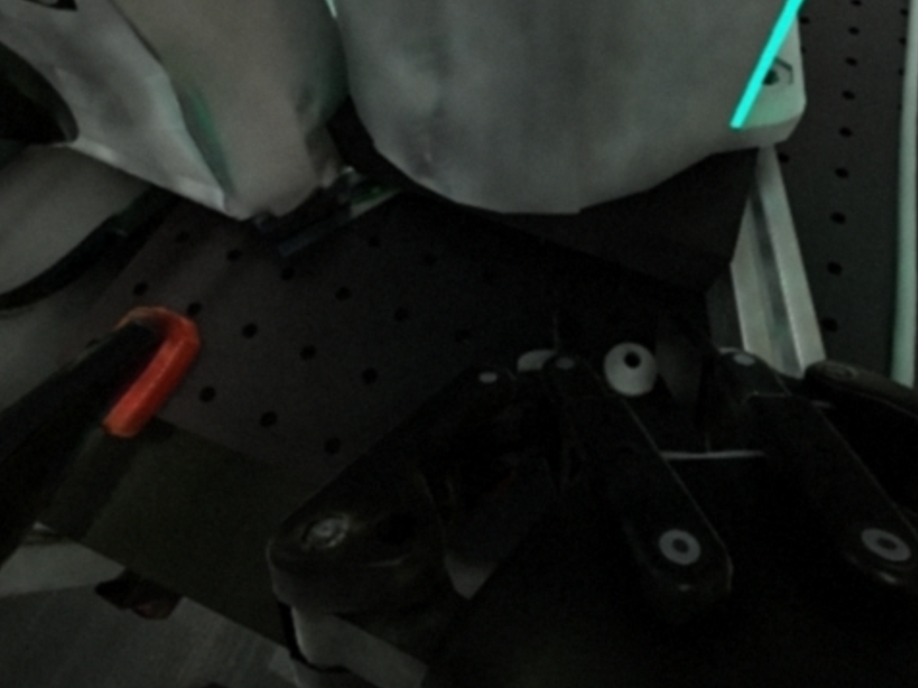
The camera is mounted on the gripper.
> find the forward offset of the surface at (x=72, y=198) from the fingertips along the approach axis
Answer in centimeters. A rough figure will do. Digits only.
8
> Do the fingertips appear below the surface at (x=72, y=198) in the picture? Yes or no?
Yes.
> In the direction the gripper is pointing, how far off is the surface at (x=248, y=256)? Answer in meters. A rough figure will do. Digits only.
0.04
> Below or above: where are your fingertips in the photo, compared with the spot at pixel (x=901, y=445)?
Above.
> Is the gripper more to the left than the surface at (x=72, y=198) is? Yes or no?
No.
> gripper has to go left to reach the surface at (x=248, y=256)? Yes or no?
Yes.
